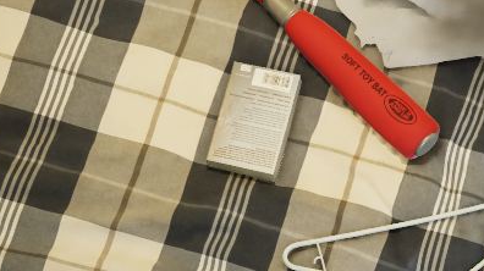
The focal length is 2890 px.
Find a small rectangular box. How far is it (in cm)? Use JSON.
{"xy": [270, 100], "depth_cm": 444.0}
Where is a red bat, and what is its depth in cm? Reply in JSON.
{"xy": [410, 133], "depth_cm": 438.4}
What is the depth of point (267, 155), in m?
4.40
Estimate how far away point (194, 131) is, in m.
4.43
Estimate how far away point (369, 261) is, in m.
4.34
